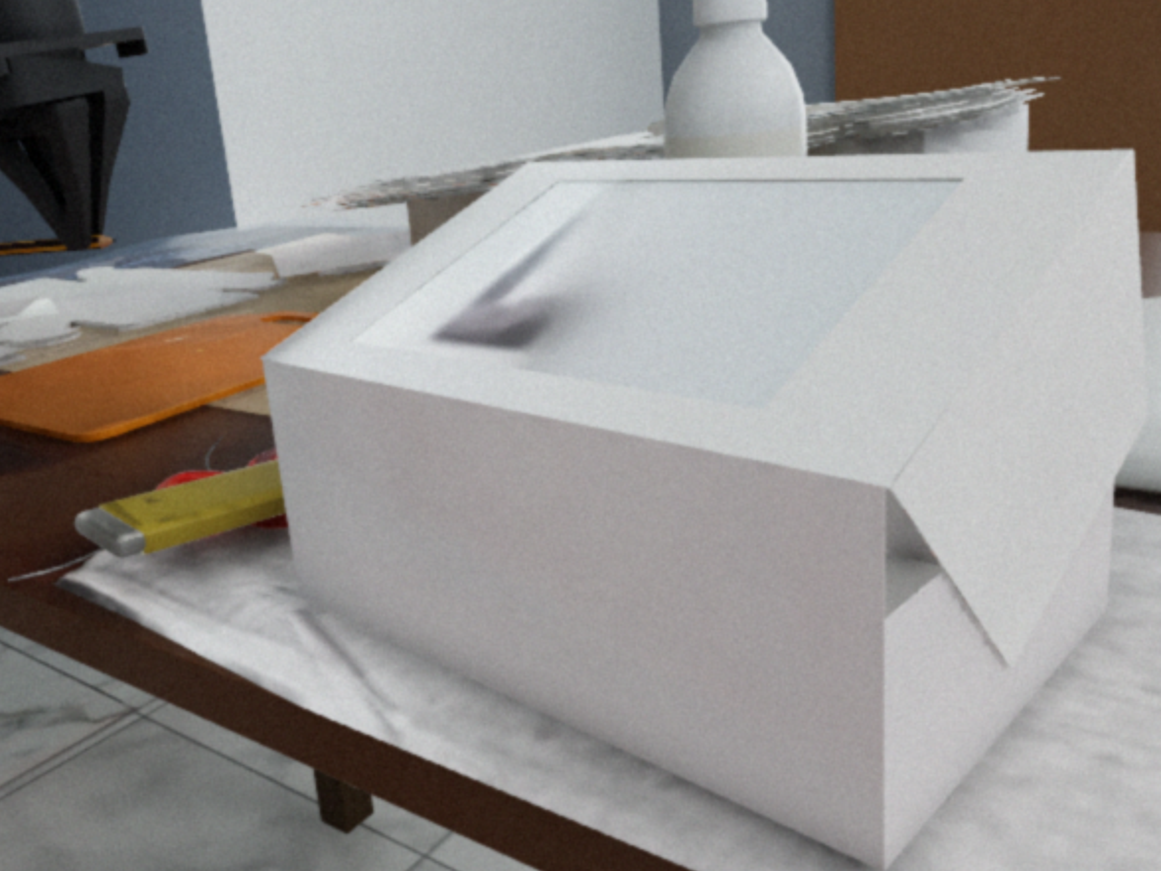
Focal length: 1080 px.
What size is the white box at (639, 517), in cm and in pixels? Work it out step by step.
Physical size: about 20.2 cm
Endpoints: (288, 525), (1113, 507)
Size in pixels = sqrt((1113 - 288)^2 + (525 - 507)^2) = 825 px
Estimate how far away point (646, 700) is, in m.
0.22
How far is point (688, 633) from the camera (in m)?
0.20
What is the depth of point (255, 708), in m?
0.28
